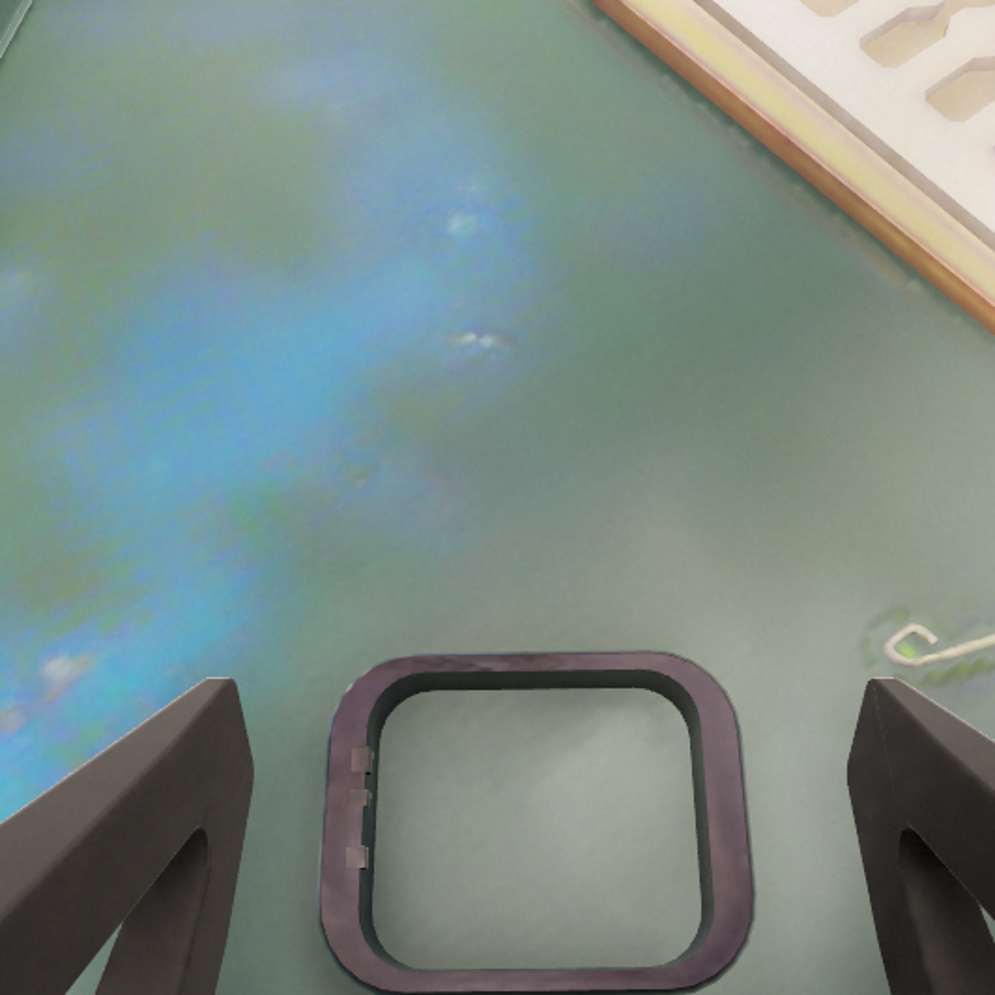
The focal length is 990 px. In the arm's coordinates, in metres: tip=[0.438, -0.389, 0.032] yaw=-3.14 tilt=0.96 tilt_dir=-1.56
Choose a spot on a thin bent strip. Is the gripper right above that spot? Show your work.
Thin bent strip: pixel (928, 659)
Spot straight below the gripper: (549, 766)
Gap right in the image ≈ 0.050 m
Gap up in the image ≈ 0.014 m
Image right, in the arm's axes = (cos(yaw), sin(yaw)) = (cos(-3.14), sin(-3.14)) = (-1.000, -0.002)
Image up, in the arm's axes = (-sin(yaw), cos(yaw)) = (0.002, -1.000)
Move = gap right × image right + gap up × image up = 0.050 × (-1.000, -0.002) + 0.014 × (0.002, -1.000) = (-0.050, -0.014) m
Goal = tip + move = (0.438, -0.389) + (-0.050, -0.014) = (0.388, -0.403) m
Length of the move = √((-0.050)² + (-0.014)²) = 0.052 m
Lined up (within 0.02 m)? 0.052 ≥ 0.02, so no
